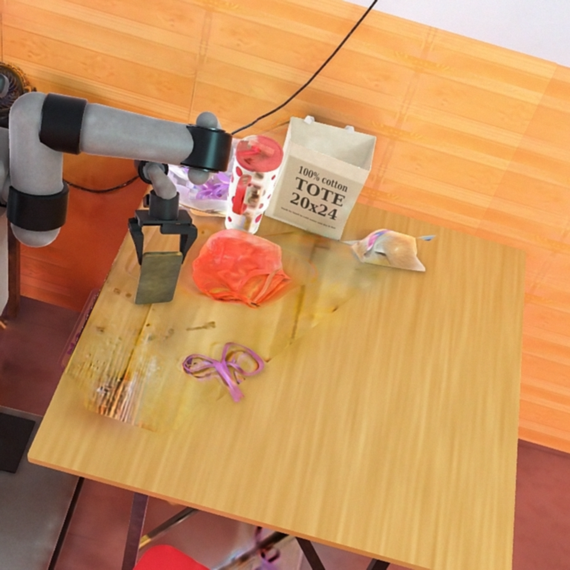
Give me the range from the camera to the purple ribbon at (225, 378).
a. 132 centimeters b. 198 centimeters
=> b. 198 centimeters
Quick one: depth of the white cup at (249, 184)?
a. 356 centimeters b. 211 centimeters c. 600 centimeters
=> b. 211 centimeters
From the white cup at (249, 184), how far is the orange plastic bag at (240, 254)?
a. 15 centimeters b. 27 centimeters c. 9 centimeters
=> a. 15 centimeters
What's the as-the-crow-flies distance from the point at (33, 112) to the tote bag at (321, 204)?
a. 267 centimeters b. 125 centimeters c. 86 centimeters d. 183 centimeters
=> c. 86 centimeters
